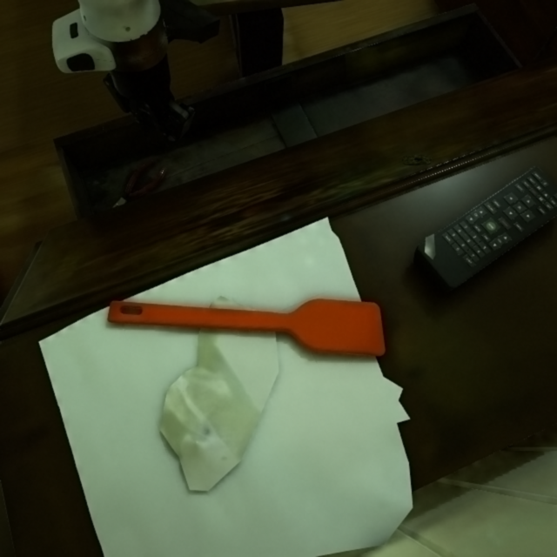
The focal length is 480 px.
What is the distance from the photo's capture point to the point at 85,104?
1840mm

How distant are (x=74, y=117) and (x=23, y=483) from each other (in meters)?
1.71

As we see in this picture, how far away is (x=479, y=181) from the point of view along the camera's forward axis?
1.701 ft

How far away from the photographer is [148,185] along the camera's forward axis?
3.018 ft

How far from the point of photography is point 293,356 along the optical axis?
1.469ft

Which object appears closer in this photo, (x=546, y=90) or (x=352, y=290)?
(x=352, y=290)

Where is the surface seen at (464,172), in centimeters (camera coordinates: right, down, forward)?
(20.3, -11.6, 52.2)

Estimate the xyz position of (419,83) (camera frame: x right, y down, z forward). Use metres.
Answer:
(0.304, -0.420, 1.025)

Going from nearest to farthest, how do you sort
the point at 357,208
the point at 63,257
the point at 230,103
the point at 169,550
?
1. the point at 169,550
2. the point at 357,208
3. the point at 63,257
4. the point at 230,103

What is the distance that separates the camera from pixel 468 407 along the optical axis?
43.5 centimetres

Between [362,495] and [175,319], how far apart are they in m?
0.23

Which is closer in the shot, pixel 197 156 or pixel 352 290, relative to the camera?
pixel 352 290

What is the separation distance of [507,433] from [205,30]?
0.56 meters

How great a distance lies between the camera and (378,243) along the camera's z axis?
1.613ft

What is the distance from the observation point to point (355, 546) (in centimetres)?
39.3

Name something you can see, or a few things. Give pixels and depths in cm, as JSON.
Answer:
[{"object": "black remote control", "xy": [464, 239], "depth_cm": 46.2}, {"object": "white paper", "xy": [312, 499], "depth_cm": 40.5}, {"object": "dark brown wooden panel", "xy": [284, 177], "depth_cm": 65.3}, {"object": "translucent crumpled sheet", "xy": [225, 379], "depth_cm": 43.6}, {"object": "red spatula", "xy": [355, 332], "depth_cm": 44.7}]

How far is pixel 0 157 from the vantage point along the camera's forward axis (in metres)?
1.75

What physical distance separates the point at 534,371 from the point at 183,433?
328 millimetres
